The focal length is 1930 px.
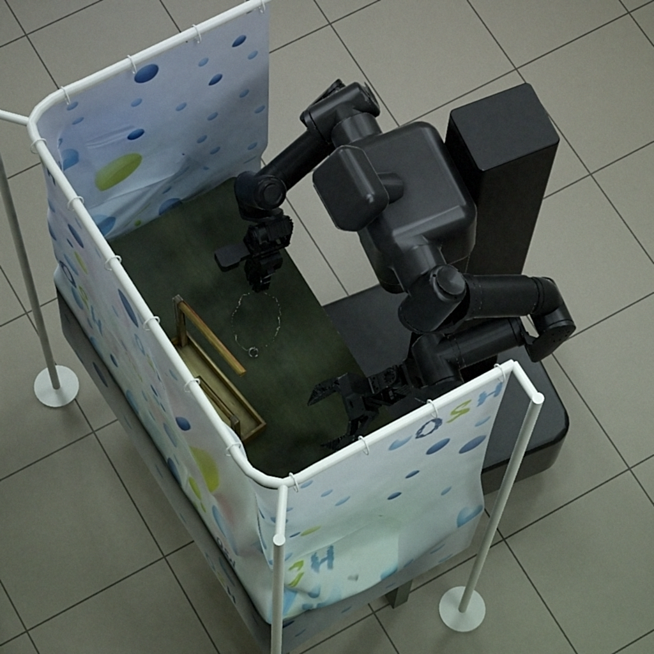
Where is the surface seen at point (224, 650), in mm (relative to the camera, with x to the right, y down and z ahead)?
(-263, 830, 4950)

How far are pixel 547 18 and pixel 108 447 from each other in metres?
1.847

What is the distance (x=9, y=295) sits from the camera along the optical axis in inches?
209.78

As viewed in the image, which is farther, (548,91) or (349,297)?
(548,91)

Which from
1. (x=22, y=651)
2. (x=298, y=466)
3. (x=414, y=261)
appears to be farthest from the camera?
(x=22, y=651)

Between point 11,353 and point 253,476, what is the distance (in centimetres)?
186.3

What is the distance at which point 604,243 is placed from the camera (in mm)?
5450

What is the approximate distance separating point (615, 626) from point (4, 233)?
199.4 centimetres

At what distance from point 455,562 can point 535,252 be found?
94.0 centimetres

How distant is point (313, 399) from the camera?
13.670ft

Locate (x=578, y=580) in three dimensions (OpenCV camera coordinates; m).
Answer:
(0.660, 0.665, 5.053)

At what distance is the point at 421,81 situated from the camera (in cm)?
564.2

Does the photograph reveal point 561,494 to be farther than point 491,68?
No

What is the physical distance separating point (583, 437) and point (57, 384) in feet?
4.675

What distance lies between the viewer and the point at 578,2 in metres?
5.768

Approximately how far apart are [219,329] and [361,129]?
2.601 feet

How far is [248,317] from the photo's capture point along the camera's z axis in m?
4.505

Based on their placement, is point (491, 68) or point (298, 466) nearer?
point (298, 466)

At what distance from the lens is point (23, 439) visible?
5162 millimetres

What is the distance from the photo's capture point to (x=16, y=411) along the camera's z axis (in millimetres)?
5193

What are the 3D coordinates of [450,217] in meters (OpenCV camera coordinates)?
(0.243, -0.215, 3.793)

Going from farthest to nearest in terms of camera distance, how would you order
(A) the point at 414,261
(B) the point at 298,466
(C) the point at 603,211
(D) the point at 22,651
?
(C) the point at 603,211 > (D) the point at 22,651 > (B) the point at 298,466 > (A) the point at 414,261

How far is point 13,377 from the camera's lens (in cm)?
523.2
